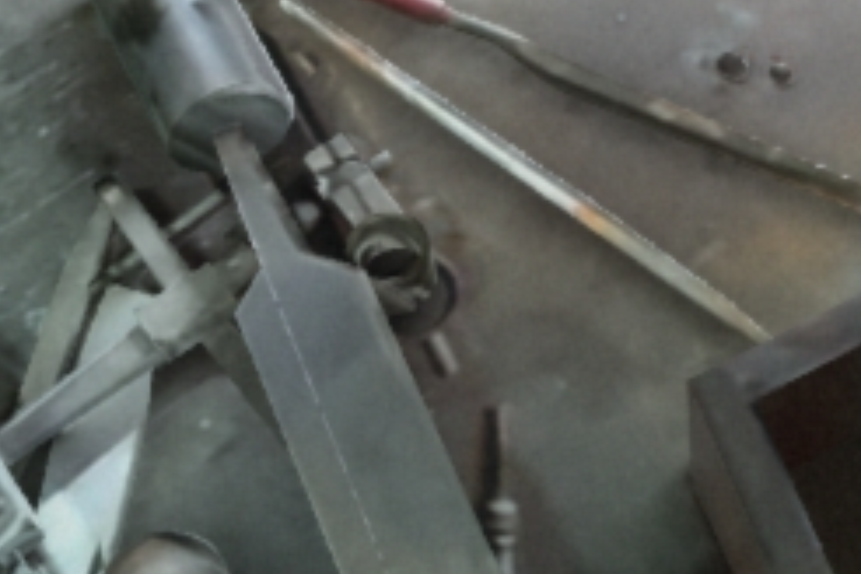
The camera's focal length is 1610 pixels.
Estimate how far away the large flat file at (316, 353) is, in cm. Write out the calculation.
Physical size ≈ 2.8 cm
Opposite edges: (262, 378), (387, 321)
Size in the image = sqrt((387 - 262)^2 + (378 - 321)^2) = 137 px
Distance from the camera = focal length * physical size / size in the image = 1610 * 2.8 / 137 = 32.9 cm
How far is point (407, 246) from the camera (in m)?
0.38
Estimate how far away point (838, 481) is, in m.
0.34
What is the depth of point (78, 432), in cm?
35.7
